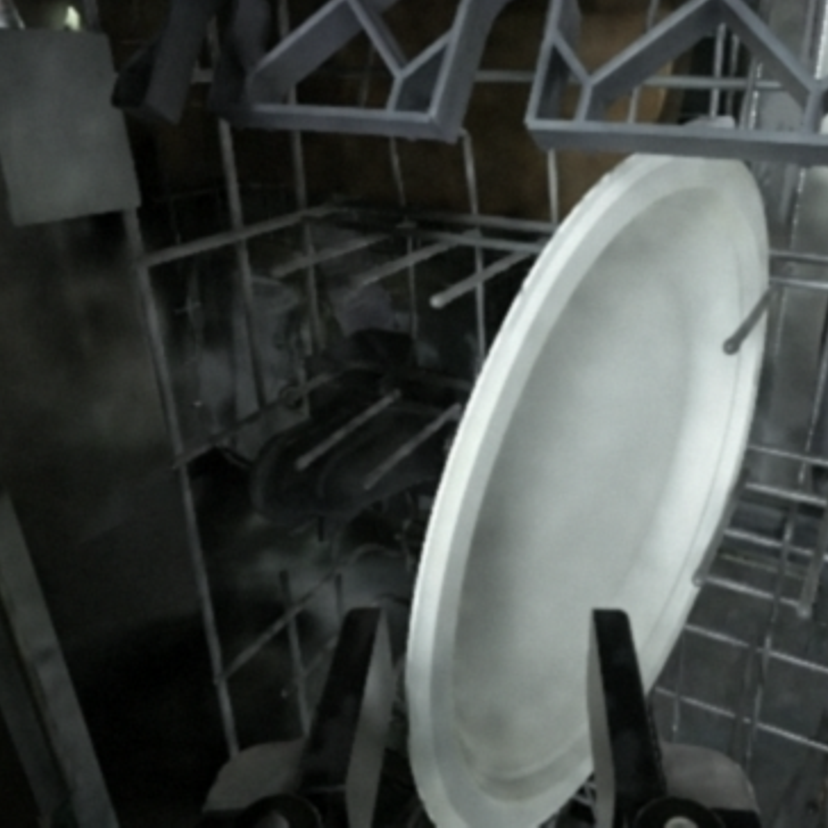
1. Which way, up or down in the wrist camera picture, should the jaws move so they point straight at the spot at 17,658?
A) up
B) down
B
2. Left of the end effector or right of it, where's the spot at 17,658?
A) left
B) right
A
3. How far forward is the spot at 1,626, measured from the fingertips along where the gripper points?
A) 1.4 centimetres
B) 2.7 centimetres
B
4. Approach-axis distance from fingertips to the spot at 17,658, please.
A) 2.6 centimetres
B) 4.7 centimetres
A
5. Which way, and how far, should the hand shift sideways to be centered on the spot at 1,626?
A) left: 11.0 centimetres
B) right: 11.0 centimetres
A
